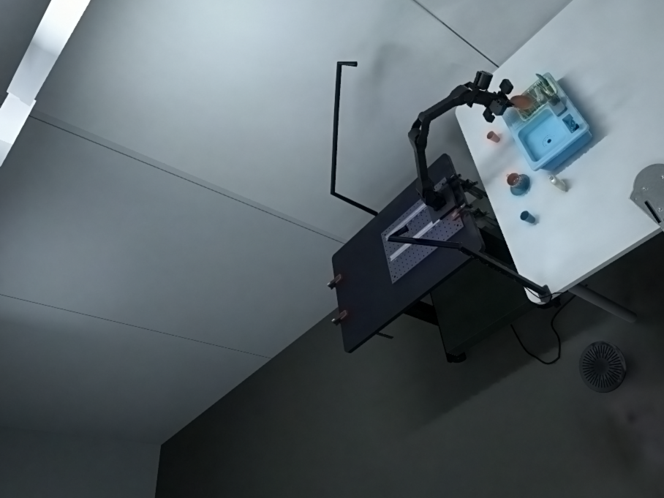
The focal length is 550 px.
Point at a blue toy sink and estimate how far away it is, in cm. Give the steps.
Pixel: (553, 120)
Opposite edges: (515, 141), (570, 100)
Size in the image = sqrt((570 - 515)**2 + (141 - 100)**2) = 69 px
Real size ~ 27.0 cm
Distance from the camera = focal length * real size / size in the image = 550 * 27.0 / 69 = 215.2 cm
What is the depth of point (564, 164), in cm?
218.5
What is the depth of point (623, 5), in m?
2.27
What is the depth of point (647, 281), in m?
2.42
